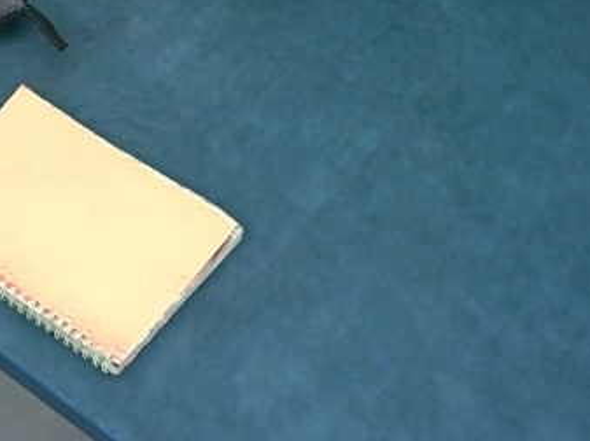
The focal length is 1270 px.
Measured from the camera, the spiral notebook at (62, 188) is 94 cm away.
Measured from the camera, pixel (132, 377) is 88 cm away.
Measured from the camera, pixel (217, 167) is 99 cm away.
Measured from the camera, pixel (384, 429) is 88 cm away.
